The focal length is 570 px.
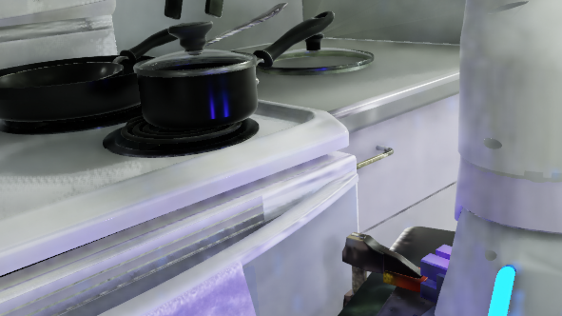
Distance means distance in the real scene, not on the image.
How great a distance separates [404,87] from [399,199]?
189 mm

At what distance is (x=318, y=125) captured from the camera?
26.68 inches

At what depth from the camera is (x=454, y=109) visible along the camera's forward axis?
99.1 centimetres

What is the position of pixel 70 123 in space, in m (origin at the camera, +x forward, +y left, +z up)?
(0.922, 0.342, 0.056)

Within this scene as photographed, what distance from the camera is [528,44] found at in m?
0.337

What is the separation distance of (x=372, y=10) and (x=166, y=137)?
0.877 metres

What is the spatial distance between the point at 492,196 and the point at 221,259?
0.805 feet

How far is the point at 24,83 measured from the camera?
0.891 meters

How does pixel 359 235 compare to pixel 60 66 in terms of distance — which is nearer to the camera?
pixel 359 235

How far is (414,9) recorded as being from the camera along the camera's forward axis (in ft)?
4.223

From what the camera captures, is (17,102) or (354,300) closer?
(354,300)

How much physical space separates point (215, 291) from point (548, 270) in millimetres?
266

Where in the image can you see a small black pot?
(172, 99)

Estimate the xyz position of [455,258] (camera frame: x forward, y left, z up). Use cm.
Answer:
(42.5, -13.1, -7.5)

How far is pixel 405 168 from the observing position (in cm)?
92.0

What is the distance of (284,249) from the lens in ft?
2.074

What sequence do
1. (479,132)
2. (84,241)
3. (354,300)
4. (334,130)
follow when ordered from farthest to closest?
(334,130) > (354,300) > (84,241) > (479,132)

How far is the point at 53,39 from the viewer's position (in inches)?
38.59
